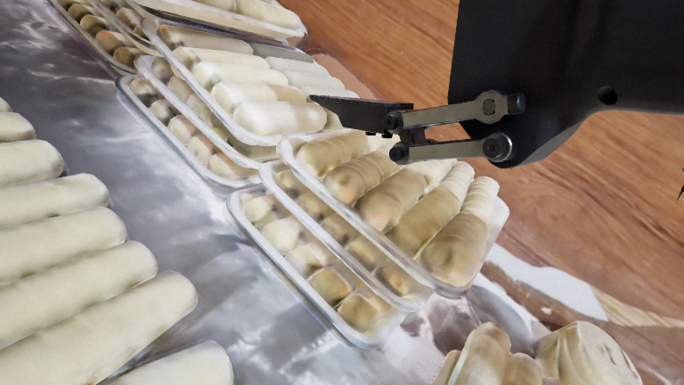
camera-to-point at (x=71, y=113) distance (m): 0.292
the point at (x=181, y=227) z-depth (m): 0.261
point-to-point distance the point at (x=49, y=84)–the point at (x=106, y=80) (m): 0.051
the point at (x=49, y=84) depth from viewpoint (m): 0.305
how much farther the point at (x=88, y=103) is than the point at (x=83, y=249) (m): 0.119
